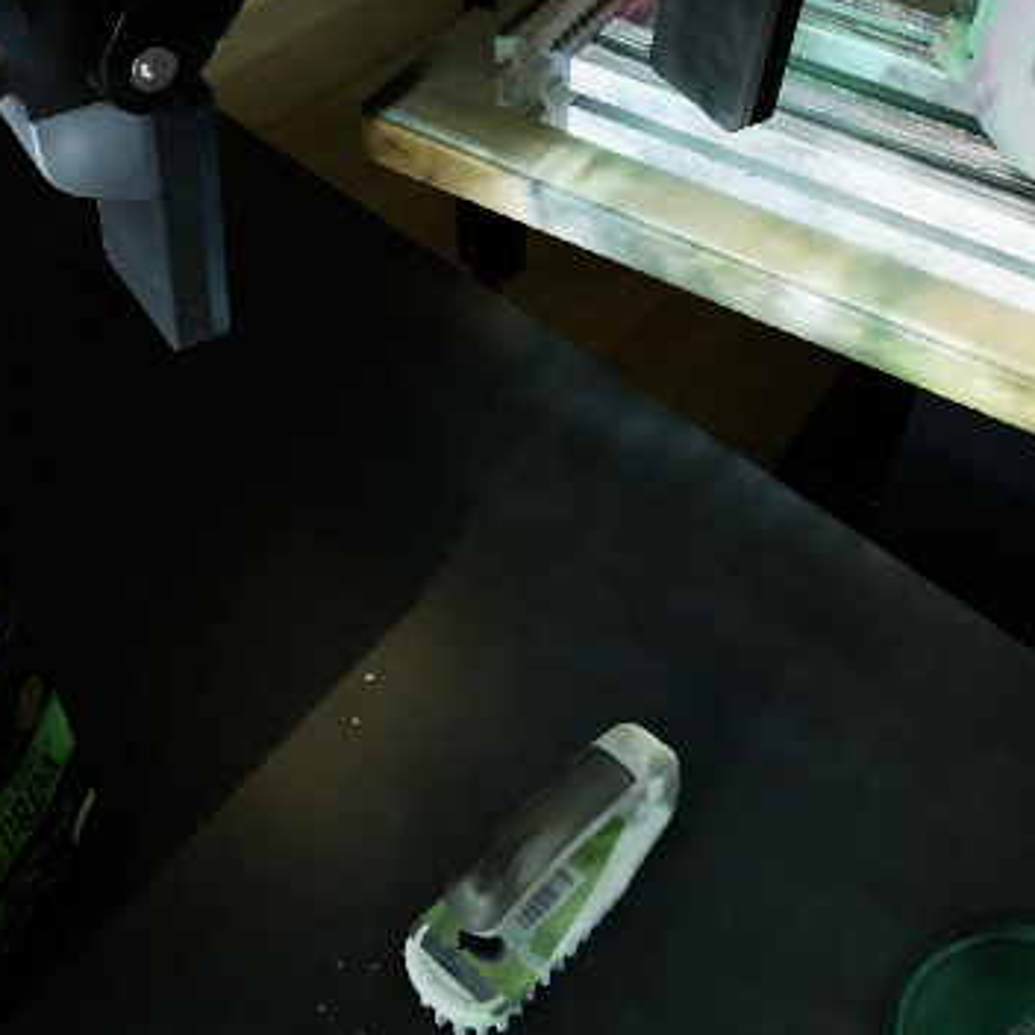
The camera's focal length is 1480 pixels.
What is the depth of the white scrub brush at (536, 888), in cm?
42.5
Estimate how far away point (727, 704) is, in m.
0.517
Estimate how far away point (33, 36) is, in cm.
14.9
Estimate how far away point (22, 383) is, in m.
0.619
